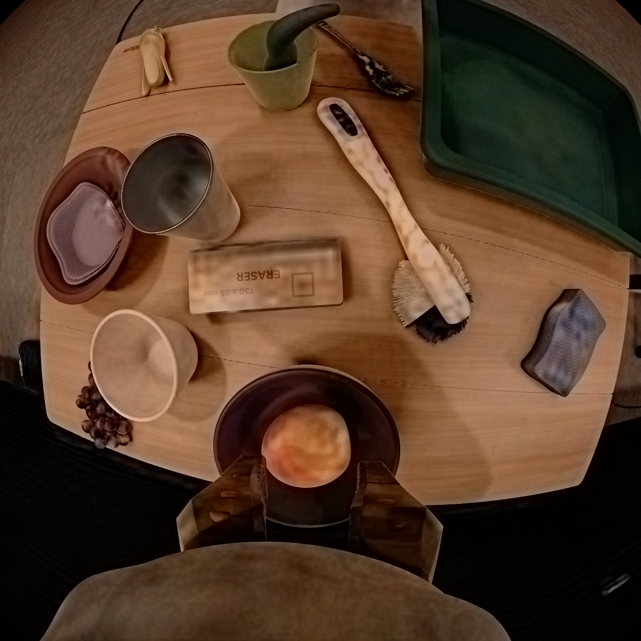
Q: Not the pixel distance, the real one: how far is the white cup near (134,363) from the block eraser near (310,262)?
A: 199 mm.
Q: Is the curved tapered toy near (287,25) at less than 61 mm from the camera?
A: No.
Q: How far away does the white cup near (134,363) sit from the point where this was shot?
A: 258 mm.
Q: I want to know how far pixel (263,482) is from the green tray near (572,173).
A: 445 mm.
Q: What's the camera depth reading for the block eraser near (310,262)?
A: 235 mm.
Q: How far off is the green tray near (572,173) from whoever took this picture?
A: 246 mm.
